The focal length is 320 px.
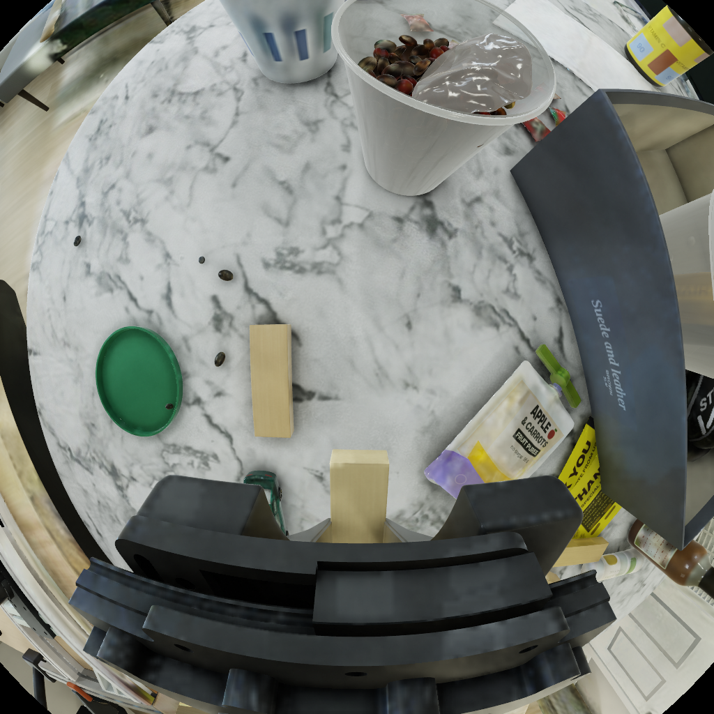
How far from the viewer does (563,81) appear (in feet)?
0.638

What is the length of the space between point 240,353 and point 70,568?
0.301 m

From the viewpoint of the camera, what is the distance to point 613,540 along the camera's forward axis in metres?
0.248

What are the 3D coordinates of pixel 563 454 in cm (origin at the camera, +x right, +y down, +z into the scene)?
(17.8, 8.4, 23.1)

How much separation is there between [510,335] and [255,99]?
0.274 meters

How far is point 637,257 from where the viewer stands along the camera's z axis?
119 mm

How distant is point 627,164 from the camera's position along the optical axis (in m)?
0.097

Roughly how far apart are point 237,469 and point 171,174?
0.779 ft

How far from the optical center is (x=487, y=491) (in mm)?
46

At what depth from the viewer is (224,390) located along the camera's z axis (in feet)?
0.713

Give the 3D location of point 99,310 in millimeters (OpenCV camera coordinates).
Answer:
(-214, -38, 207)

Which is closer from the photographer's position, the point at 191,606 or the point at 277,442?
the point at 191,606

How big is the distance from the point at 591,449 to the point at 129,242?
430 mm

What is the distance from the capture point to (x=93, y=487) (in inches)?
8.79

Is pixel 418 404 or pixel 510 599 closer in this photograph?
pixel 510 599

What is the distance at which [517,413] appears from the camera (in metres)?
0.201

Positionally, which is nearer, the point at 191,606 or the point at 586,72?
the point at 191,606
